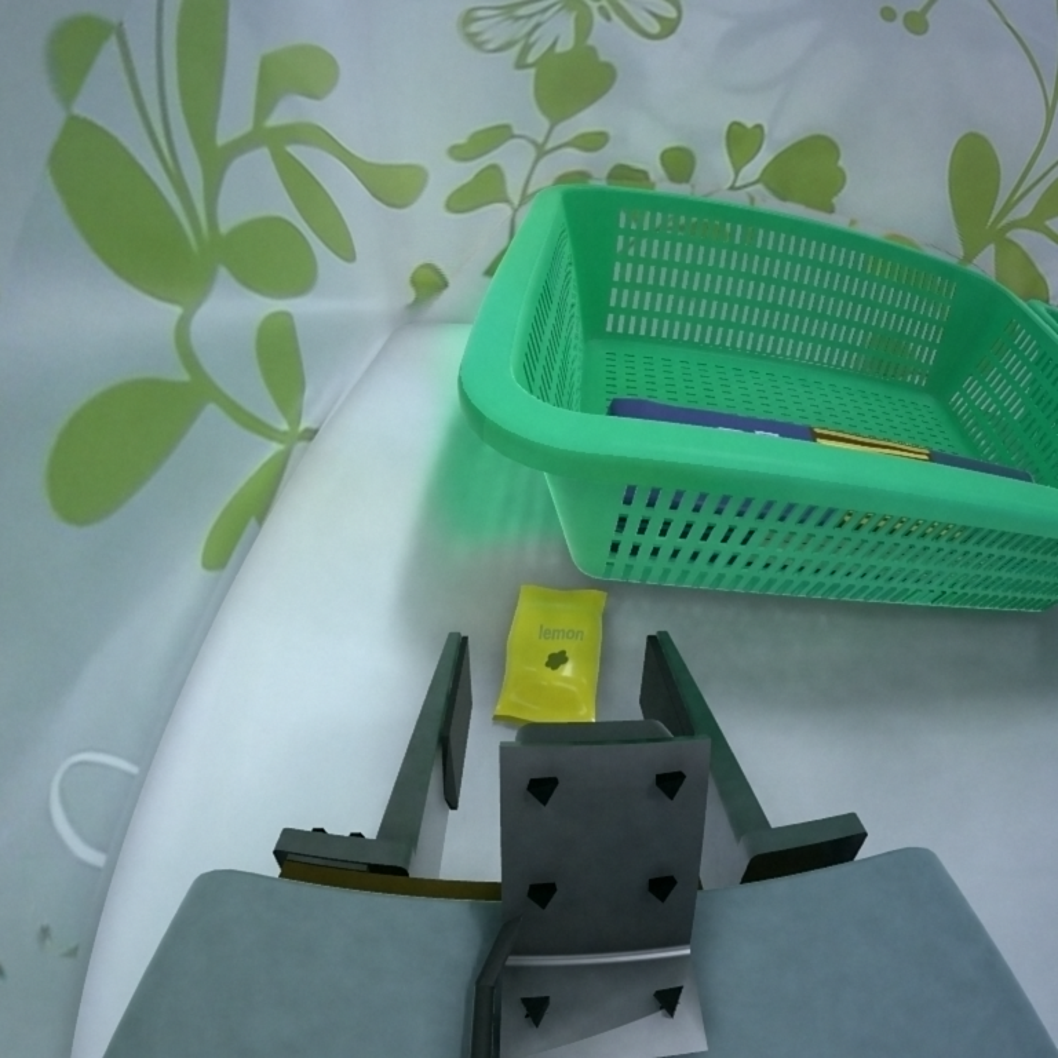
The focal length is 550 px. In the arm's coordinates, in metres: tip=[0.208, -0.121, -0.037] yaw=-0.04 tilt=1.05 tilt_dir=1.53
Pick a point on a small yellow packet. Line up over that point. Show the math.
Small yellow packet: pixel (535, 677)
Where the gripper would land: (556, 684)
Error right in the image ≈ -0.008 m
Error up in the image ≈ 0.003 m
Image right, in the arm's axes = (cos(yaw), sin(yaw)) = (cos(-0.04), sin(-0.04)) = (0.999, -0.040)
Image up, in the arm's axes = (-sin(yaw), cos(yaw)) = (0.040, 0.999)
Move = error right · image right + error up · image up = -0.008 · (0.999, -0.040) + 0.003 · (0.040, 0.999) = (-0.008, 0.003) m
Goal = tip + move = (0.208, -0.121) + (-0.008, 0.003) = (0.200, -0.118) m
Distance to move = √((-0.008)² + 0.003²) = 0.009 m
Lined up before moving (within 0.02 m)? 0.009 < 0.02, so yes
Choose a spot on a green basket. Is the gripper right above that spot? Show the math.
Green basket: pixel (548, 284)
Where the gripper would land: (556, 684)
Error right in the image ≈ -0.003 m
Error up in the image ≈ 0.147 m
Image right, in the arm's axes = (cos(yaw), sin(yaw)) = (cos(-0.04), sin(-0.04)) = (0.999, -0.040)
Image up, in the arm's axes = (-sin(yaw), cos(yaw)) = (0.040, 0.999)
Move = error right · image right + error up · image up = -0.003 · (0.999, -0.040) + 0.147 · (0.040, 0.999) = (0.003, 0.147) m
Goal = tip + move = (0.208, -0.121) + (0.003, 0.147) = (0.211, 0.026) m
Distance to move = √(0.003² + 0.147²) = 0.147 m
Lined up (within 0.02 m)? 0.147 ≥ 0.02, so no
